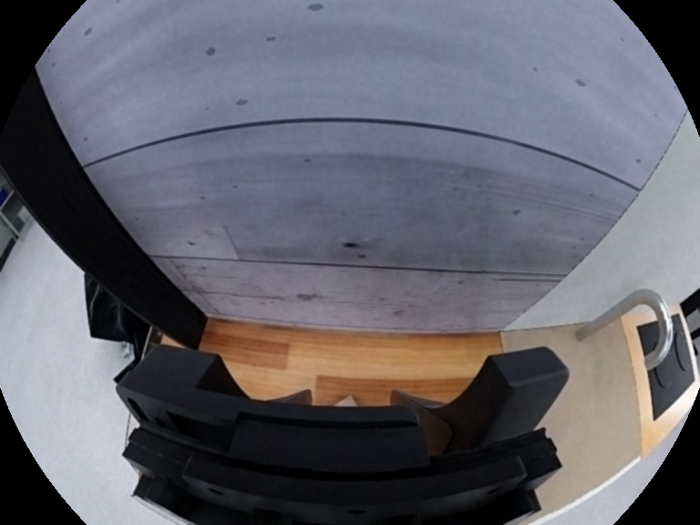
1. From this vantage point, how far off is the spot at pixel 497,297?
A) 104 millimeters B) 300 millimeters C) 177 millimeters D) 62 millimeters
C
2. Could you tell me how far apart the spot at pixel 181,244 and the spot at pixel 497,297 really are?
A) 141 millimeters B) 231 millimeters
B
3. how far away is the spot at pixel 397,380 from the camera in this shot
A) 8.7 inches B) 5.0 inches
A
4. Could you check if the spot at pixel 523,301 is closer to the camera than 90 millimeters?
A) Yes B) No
B
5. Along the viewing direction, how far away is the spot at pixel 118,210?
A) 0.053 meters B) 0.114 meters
B
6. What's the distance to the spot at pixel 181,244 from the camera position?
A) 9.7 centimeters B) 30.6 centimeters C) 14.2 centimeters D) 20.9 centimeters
C
